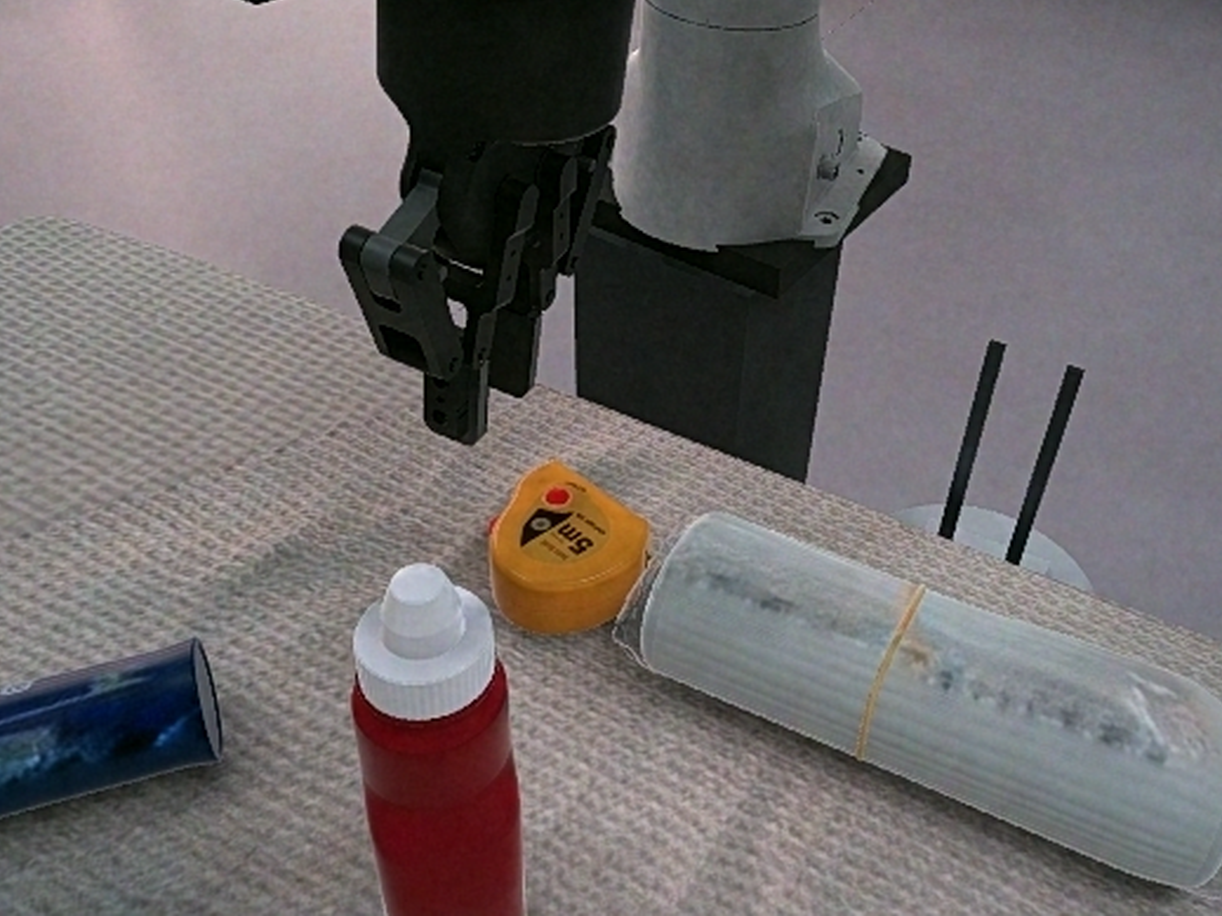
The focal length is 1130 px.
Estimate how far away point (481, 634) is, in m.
0.31
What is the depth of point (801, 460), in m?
0.95
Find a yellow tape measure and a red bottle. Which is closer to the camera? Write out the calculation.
Yellow tape measure: pixel (580, 580), depth ≈ 47.5 cm
Red bottle: pixel (427, 782), depth ≈ 31.4 cm
Compare the depths: 31.4 < 47.5
Closer to the camera: red bottle
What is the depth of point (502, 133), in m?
0.33
